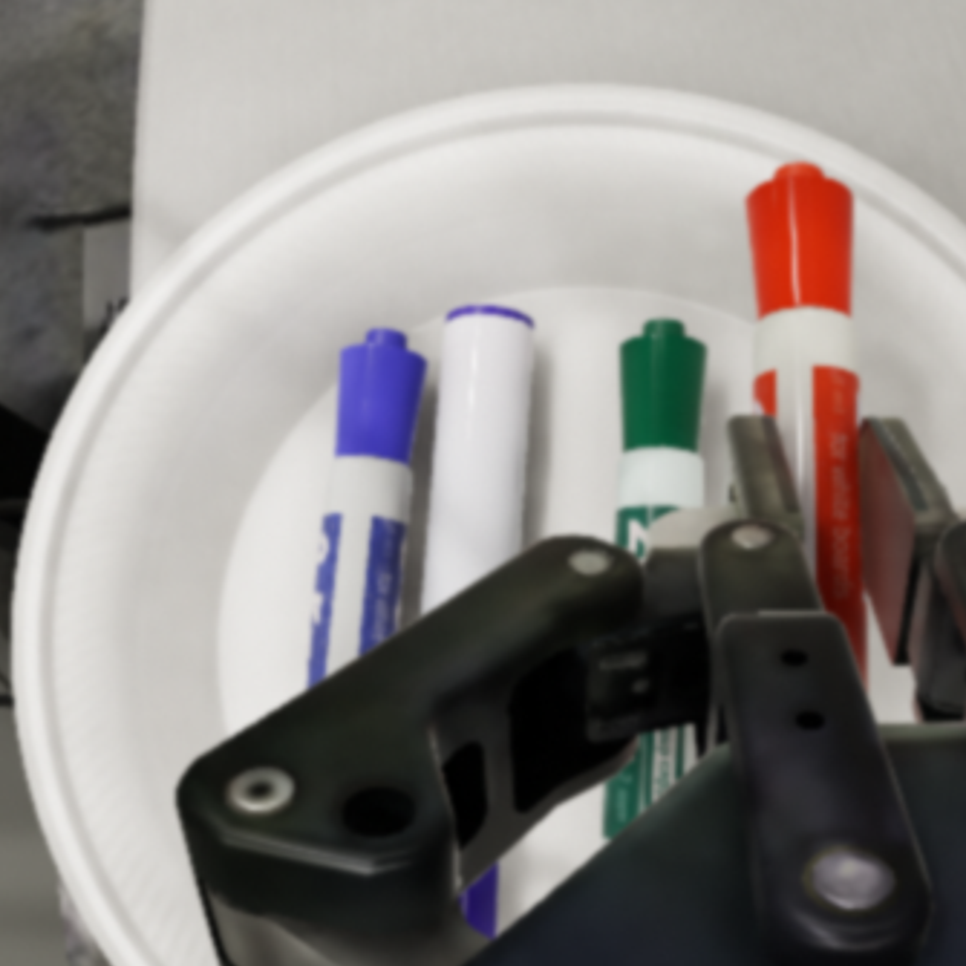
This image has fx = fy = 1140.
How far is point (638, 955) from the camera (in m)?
0.07
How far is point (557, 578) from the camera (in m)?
0.12
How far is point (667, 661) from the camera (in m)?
0.12
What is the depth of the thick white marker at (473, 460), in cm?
22.3
